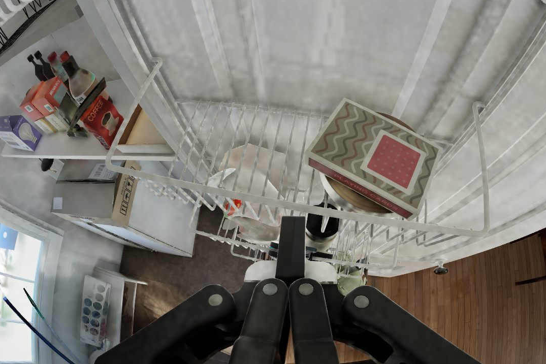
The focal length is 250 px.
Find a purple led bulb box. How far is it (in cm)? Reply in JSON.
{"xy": [30, 137], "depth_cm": 49.7}
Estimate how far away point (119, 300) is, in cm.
111.7
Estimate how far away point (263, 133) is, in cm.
23.3
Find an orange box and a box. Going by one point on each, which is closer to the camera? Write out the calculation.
Orange box: at (47, 94), depth: about 43.4 cm
Box: at (381, 150), depth: about 18.4 cm
Depths: 18.4 < 43.4
Answer: box
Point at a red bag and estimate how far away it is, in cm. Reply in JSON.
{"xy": [103, 111], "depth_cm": 45.9}
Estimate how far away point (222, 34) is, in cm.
18.4
